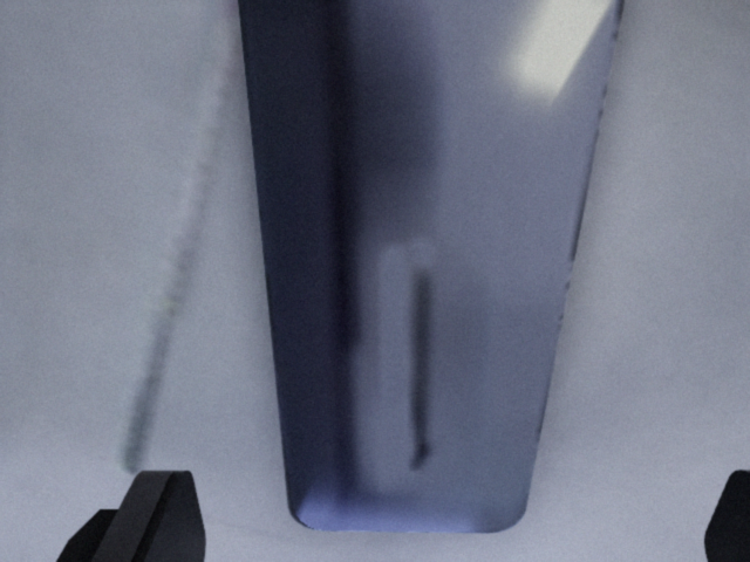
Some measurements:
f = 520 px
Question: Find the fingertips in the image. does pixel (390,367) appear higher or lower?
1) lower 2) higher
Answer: 2

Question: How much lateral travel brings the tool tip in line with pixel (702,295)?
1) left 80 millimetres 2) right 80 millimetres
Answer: 2

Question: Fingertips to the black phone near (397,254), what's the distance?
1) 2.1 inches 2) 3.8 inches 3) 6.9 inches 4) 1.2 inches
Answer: 1

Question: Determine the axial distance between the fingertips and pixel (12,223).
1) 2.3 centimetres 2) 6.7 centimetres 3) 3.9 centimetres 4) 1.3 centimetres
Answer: 2

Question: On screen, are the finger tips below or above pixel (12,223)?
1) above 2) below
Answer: 2

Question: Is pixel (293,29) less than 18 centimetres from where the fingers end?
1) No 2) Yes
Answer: 2

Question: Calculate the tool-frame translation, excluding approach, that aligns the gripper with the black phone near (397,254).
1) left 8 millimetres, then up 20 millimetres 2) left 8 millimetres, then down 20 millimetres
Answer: 1

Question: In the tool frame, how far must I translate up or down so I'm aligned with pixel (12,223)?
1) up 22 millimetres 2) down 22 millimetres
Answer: 1

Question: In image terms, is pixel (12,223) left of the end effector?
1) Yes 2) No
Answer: 1

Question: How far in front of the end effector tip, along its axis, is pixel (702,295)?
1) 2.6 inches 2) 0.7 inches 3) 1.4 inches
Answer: 1

